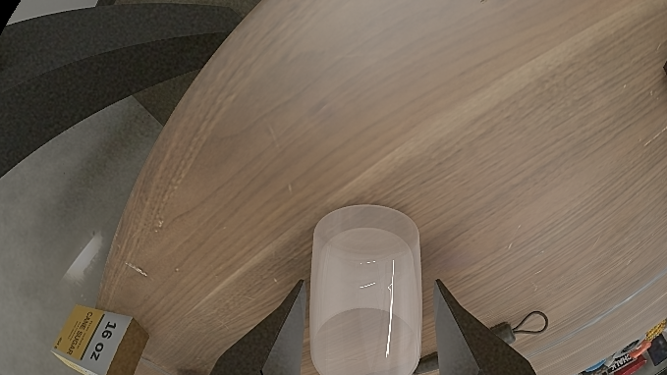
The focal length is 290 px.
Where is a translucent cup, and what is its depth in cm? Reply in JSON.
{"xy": [383, 262], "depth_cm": 12.9}
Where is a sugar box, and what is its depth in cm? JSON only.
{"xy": [121, 345], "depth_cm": 24.3}
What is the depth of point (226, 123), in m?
0.140
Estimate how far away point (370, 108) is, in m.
0.139
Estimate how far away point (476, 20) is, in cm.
10.8
